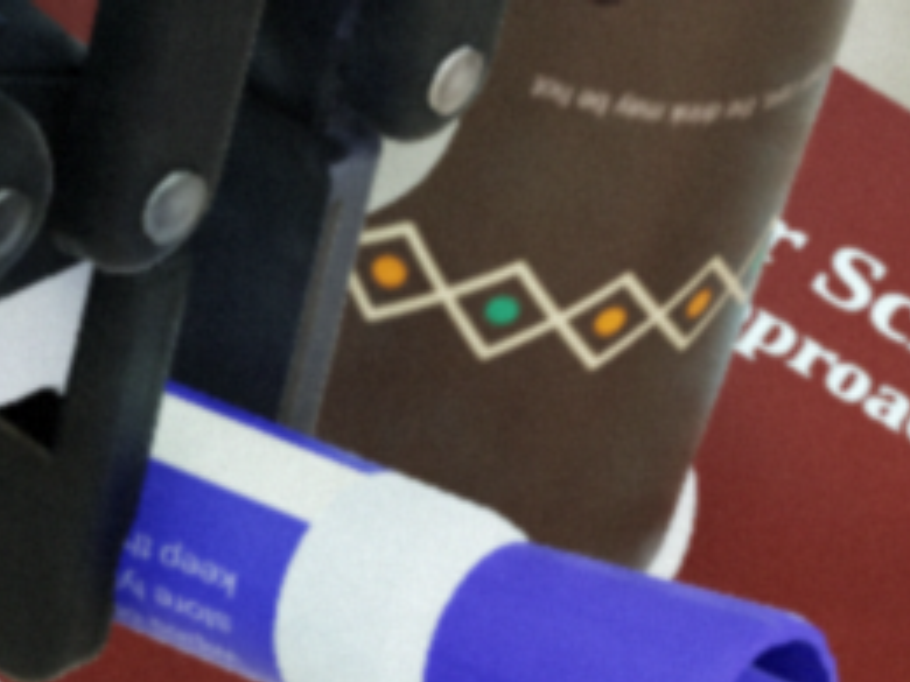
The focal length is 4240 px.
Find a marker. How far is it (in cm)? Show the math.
Location: (229, 547)
Endpoints: (254, 681), (349, 455)
Apparent size = √((349 − 254)² + (681 − 455)²) = 245 px
Physical size ≈ 1.7 cm
Distance from the camera = focal length × physical size / apparent size = 4240 × 1.7 / 245 = 29.4 cm
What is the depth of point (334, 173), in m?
0.291
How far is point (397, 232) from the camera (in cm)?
45.0
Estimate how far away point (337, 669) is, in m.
0.286
